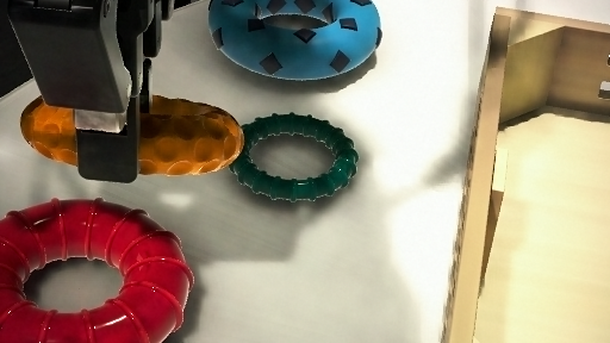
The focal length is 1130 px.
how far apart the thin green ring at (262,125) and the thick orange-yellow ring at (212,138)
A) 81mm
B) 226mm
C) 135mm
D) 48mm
C
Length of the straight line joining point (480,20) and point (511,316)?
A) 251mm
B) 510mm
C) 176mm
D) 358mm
A
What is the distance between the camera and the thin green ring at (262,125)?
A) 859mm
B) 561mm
B
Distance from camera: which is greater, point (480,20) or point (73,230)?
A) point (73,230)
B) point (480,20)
B
